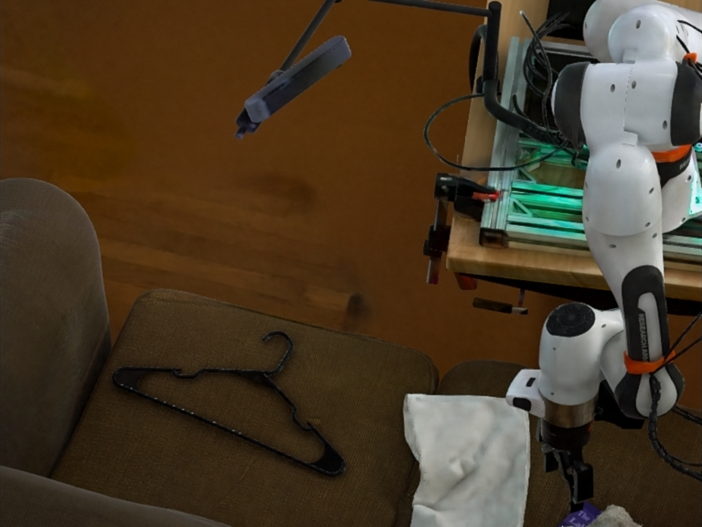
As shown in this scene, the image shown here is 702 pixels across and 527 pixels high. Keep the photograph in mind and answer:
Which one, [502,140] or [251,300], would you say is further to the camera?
[251,300]

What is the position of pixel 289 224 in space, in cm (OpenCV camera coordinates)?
(-12.0, -7.6, 547.0)

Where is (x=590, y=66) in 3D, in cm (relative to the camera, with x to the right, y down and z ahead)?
(32.9, -27.1, 387.6)

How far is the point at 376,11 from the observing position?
5.923 m

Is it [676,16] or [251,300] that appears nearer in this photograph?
[676,16]

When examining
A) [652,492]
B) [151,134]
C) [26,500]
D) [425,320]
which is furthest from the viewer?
[151,134]

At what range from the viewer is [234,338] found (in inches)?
180.35

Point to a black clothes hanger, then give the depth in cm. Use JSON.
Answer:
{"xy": [124, 375], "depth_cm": 451.4}

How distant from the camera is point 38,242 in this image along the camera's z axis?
4386 millimetres

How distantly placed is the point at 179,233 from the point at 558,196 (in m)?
1.188

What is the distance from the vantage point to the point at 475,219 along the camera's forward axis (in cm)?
445.5

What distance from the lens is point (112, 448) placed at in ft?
14.533

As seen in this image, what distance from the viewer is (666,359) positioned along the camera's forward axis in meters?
3.947

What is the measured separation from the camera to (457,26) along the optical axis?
5895 mm

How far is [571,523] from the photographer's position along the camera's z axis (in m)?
4.343

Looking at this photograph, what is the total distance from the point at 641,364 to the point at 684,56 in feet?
1.424

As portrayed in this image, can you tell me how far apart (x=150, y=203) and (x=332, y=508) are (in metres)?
1.293

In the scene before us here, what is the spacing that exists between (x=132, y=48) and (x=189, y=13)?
163 mm
